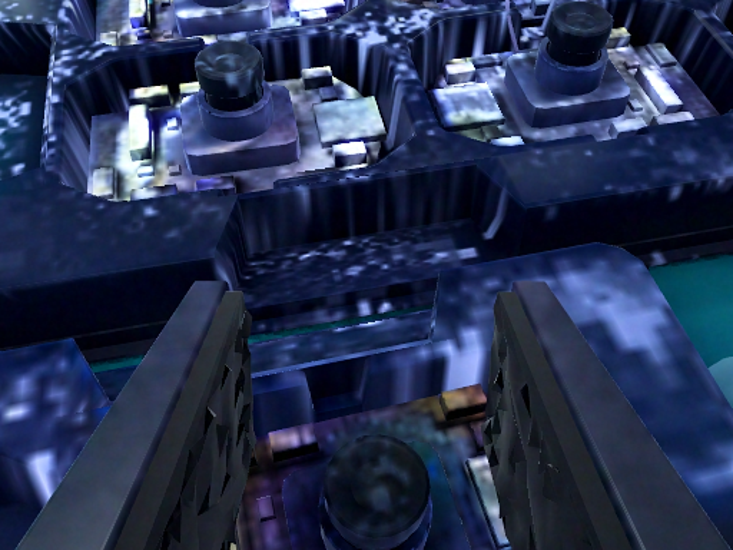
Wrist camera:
Query: Jaw opening for the black lens at <231, 73> (cm)?
Result: 1.4 centimeters.
Query: Depth estimate for the black lens at <231, 73>, please. (Unit: cm)
Result: 14.8 centimeters.
